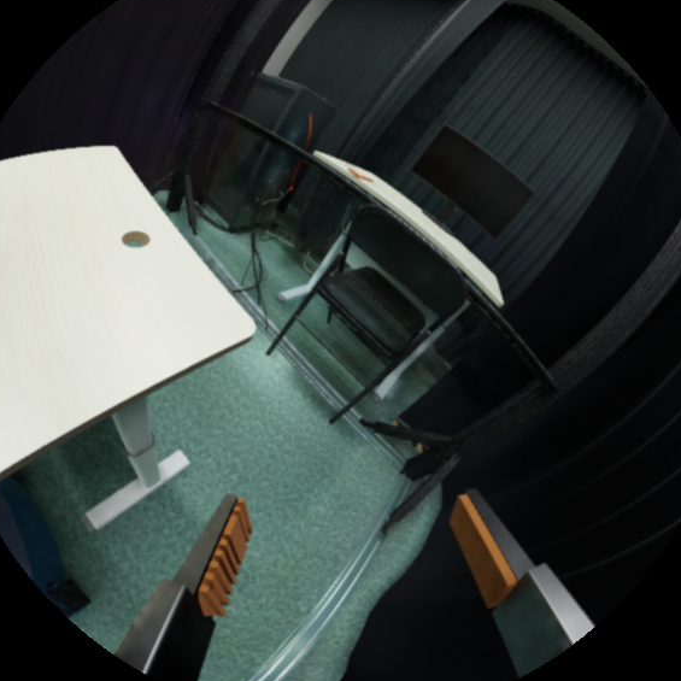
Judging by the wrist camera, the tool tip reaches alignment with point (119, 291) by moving up.
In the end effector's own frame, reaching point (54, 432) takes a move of 25.6 cm left, 4.0 cm down and 5.8 cm forward.
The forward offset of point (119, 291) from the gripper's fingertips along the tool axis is 21.0 cm.
